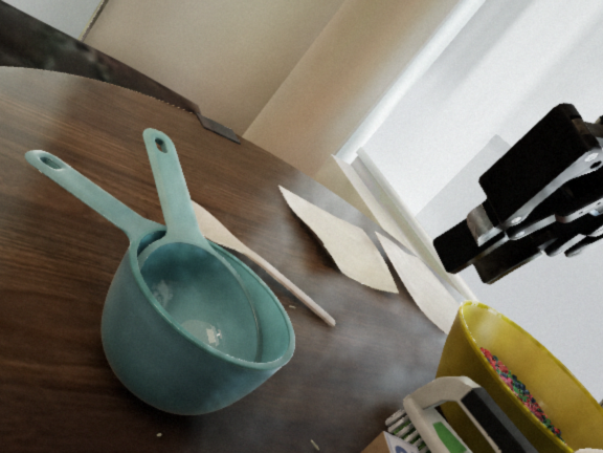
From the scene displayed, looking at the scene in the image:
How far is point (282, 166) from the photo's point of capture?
2.488 feet

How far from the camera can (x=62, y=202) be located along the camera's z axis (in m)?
0.411

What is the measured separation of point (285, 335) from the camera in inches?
13.59

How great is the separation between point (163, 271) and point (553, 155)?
19.8 centimetres

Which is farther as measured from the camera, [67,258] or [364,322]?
[364,322]

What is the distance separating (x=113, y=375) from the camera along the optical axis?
12.77 inches

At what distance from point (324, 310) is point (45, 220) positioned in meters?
0.223

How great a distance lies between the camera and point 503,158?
32.8 cm

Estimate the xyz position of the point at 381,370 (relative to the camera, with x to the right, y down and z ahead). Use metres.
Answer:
(0.061, 0.109, 0.521)

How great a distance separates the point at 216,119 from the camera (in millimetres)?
2069

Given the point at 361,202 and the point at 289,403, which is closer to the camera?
the point at 289,403

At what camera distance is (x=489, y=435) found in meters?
0.416

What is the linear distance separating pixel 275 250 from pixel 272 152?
1453mm

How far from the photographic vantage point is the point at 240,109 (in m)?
2.079

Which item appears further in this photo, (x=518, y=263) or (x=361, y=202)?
(x=361, y=202)

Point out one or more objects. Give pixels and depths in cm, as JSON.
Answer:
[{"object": "wooden spoon", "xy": [225, 236], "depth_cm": 50.8}, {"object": "white paper", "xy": [362, 259], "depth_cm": 68.5}]

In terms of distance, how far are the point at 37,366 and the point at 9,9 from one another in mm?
1399

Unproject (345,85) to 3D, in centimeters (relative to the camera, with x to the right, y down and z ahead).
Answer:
(12.0, -37.9, 185.2)
